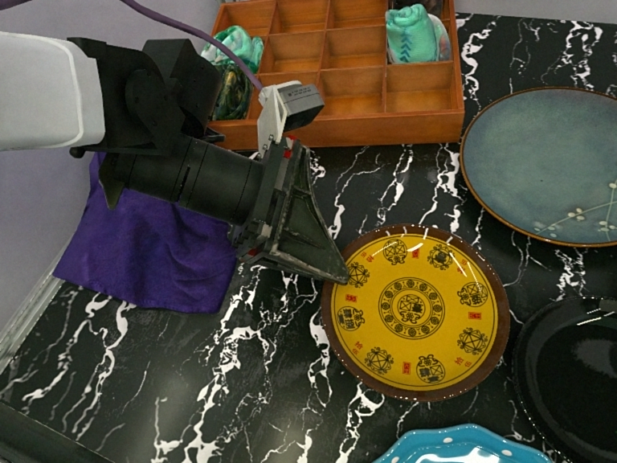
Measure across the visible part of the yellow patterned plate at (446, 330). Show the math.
True size: about 15.2 cm
Edge pixels: (372, 388), (460, 237)
Size in pixels = sqrt((460 - 372)^2 + (388 - 237)^2) = 175 px
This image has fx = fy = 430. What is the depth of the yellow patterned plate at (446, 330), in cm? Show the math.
Depth = focal length * true size / size in pixels = 430 * 15.2 / 175 = 37.3 cm
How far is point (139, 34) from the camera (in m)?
0.62
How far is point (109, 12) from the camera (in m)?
0.57
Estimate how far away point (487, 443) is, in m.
0.34
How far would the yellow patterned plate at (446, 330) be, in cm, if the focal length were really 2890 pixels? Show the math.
Depth = focal length * true size / size in pixels = 2890 * 15.2 / 175 = 251.0 cm
